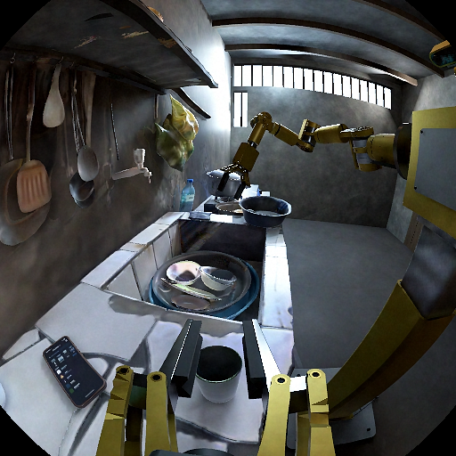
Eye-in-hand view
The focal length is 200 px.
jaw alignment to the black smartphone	309 millimetres to the left / 183 millimetres down
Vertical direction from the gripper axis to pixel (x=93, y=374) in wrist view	down
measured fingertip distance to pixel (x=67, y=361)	370 millimetres
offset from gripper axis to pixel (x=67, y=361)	313 millimetres to the left / 181 millimetres down
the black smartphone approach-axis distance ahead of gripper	73 millimetres
